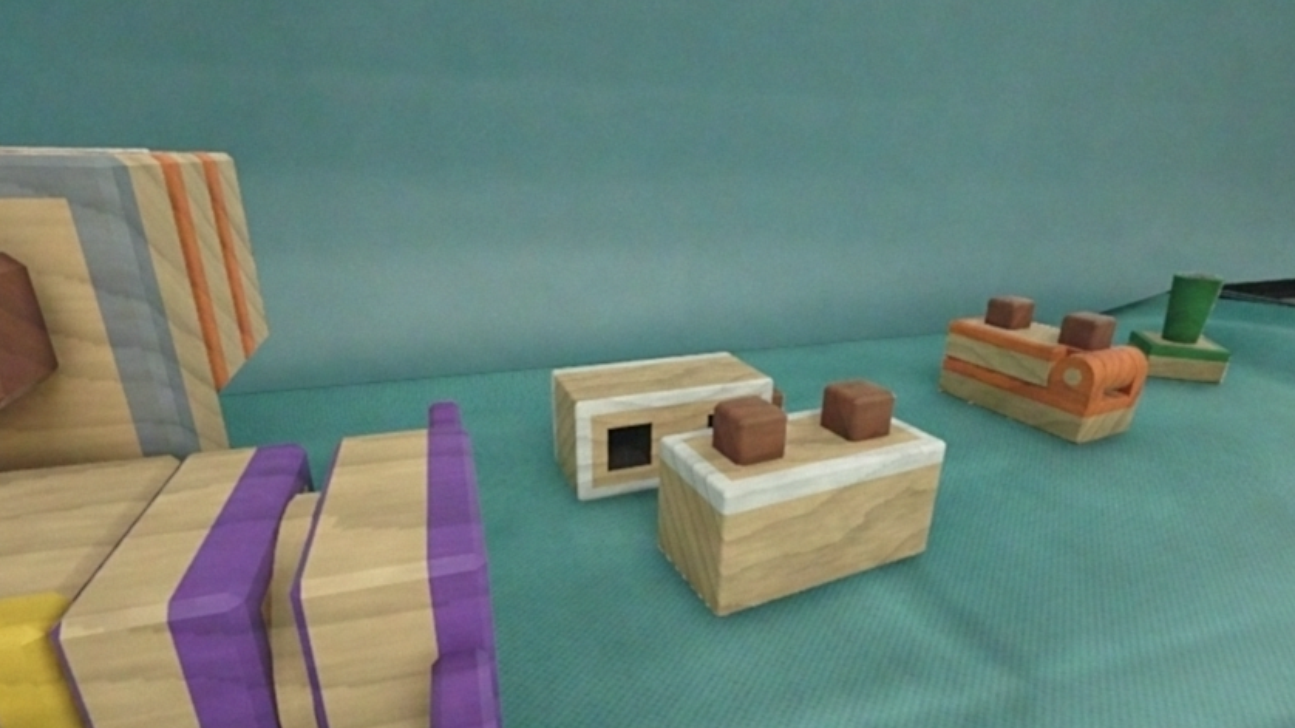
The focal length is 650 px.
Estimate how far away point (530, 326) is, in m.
0.306
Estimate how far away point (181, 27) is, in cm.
25.2
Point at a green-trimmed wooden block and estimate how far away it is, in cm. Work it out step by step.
Location: (1182, 312)
Endpoints: (1175, 380), (1187, 272)
Size in the image = √((1187 − 1175)² + (380 − 272)²) = 109 px
Actual size ≈ 5.0 cm
Distance = focal length × actual size ÷ size in the image = 650 × 5.0 ÷ 109 = 29.8 cm
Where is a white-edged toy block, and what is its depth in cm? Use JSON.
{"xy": [791, 517], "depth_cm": 14.2}
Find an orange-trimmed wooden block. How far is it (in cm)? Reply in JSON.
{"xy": [1003, 371], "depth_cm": 25.5}
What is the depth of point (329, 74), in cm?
27.2
